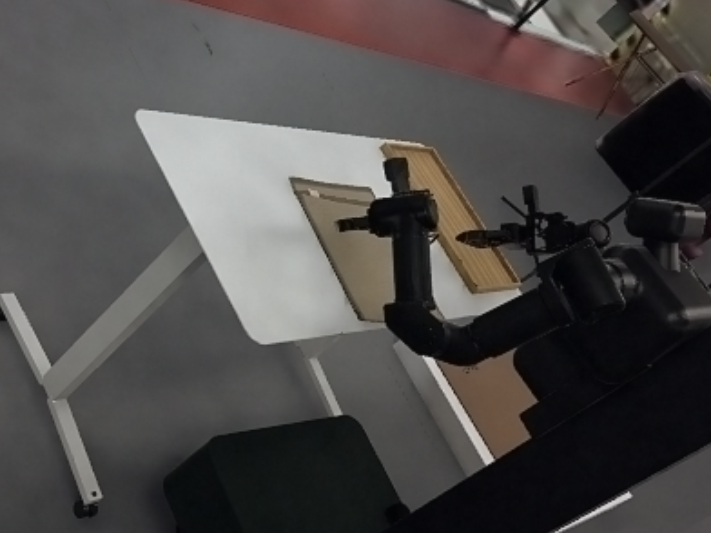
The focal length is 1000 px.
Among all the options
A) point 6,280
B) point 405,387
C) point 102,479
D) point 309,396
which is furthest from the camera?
point 405,387

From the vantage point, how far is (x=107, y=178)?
10.569 feet

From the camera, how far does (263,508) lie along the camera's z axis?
2.346 m

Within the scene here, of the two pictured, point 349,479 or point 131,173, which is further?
point 131,173

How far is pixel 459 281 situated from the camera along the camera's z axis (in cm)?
267.6

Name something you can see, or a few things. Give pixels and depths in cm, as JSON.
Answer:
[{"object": "white box", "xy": [448, 425], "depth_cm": 363.7}]

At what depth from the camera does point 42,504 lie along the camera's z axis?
2.313m

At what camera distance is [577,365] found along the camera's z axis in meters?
2.008

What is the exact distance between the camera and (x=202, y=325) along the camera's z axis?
122.15 inches

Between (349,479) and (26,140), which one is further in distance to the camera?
(26,140)

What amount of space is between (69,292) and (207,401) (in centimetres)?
51.2

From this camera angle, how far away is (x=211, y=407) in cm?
290.9

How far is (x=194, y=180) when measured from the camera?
2.106 m

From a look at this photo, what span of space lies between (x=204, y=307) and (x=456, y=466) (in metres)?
1.112

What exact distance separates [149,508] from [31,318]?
1.981ft

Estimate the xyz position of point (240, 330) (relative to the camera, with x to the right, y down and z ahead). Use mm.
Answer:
(-374, 209, 3216)

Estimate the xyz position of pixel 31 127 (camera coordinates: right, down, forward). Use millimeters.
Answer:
(-1031, -442, 3112)

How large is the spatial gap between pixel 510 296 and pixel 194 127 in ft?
3.540
